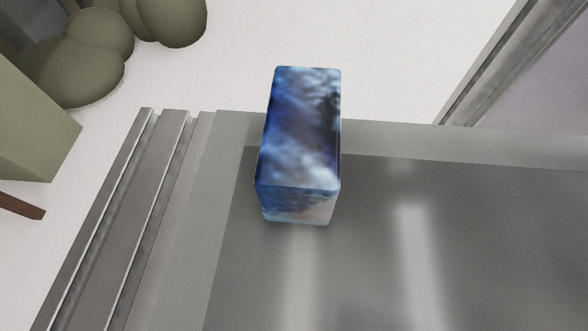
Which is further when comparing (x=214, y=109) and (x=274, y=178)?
(x=214, y=109)

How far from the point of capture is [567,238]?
15.8cm

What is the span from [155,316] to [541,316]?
0.20 meters

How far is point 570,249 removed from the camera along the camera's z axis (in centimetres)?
15.5

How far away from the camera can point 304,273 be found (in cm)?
15.0

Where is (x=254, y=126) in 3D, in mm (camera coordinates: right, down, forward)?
(-30, -30, 202)

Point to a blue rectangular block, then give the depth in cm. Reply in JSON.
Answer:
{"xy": [288, 151], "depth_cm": 12.8}

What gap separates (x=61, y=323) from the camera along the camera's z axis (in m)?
0.15

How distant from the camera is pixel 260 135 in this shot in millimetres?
198

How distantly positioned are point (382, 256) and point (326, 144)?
0.08 meters

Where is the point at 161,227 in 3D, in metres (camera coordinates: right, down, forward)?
(-0.083, 0.038, 0.167)

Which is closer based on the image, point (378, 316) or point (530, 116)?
point (378, 316)

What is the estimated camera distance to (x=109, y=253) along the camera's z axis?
0.16 m

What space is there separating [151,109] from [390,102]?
3.831 feet

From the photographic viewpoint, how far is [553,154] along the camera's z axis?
18.7 cm

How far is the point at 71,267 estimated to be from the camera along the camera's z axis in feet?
0.51

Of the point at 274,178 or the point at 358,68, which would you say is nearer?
the point at 274,178

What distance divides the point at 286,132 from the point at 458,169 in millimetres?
126
